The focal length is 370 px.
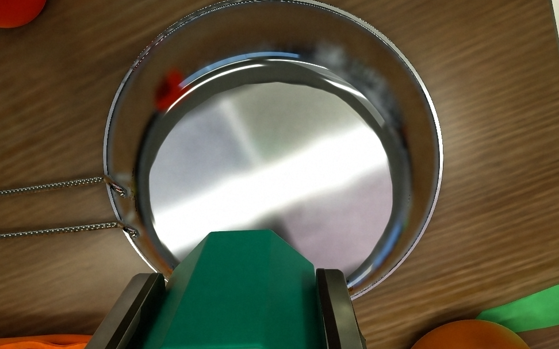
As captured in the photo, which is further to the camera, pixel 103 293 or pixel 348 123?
pixel 103 293

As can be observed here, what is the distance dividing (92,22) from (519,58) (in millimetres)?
154

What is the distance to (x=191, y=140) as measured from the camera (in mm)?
121

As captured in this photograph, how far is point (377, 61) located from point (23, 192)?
0.145m

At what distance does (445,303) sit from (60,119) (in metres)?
0.181

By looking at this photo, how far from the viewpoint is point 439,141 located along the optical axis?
14.3cm

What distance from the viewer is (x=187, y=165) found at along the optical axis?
0.123m

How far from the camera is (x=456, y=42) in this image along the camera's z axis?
13.2 cm

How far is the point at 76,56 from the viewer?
0.444 feet

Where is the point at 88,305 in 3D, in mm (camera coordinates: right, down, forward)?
(-87, 60, 170)

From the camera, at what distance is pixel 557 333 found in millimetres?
173

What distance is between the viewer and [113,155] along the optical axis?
0.140 meters

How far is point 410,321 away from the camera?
0.172 metres

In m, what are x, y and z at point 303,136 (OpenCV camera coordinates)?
(0.008, -0.012, 0.119)

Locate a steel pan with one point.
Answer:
(349,156)

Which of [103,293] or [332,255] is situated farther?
[103,293]

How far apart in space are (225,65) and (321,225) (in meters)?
0.062
